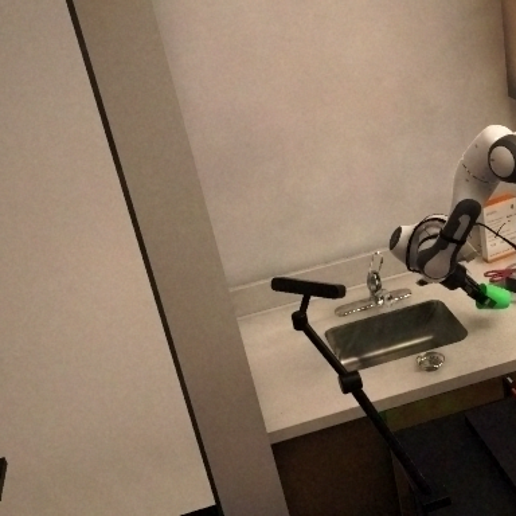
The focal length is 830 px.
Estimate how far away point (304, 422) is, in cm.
207.7
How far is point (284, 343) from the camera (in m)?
2.437
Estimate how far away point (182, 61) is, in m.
2.294
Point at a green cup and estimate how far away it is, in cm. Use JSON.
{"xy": [493, 294], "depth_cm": 227.1}
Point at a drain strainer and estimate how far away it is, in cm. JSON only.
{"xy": [425, 358], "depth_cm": 223.6}
